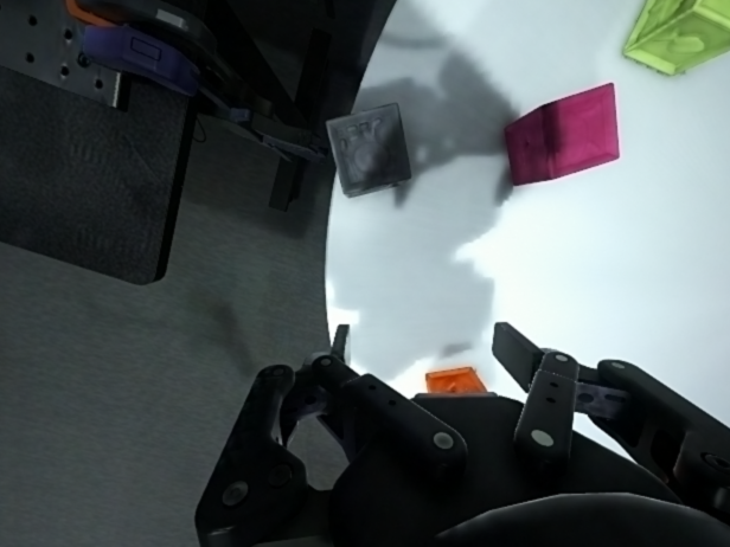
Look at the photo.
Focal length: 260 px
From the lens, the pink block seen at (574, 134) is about 196 millimeters away.
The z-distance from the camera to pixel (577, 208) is 259 millimeters.
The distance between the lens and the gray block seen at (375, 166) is 201 millimeters.
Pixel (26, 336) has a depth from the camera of 1111 millimeters.
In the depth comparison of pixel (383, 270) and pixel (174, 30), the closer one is pixel (174, 30).
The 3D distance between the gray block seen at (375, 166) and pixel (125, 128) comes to 215 millimeters.
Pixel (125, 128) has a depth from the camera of 227 millimeters.
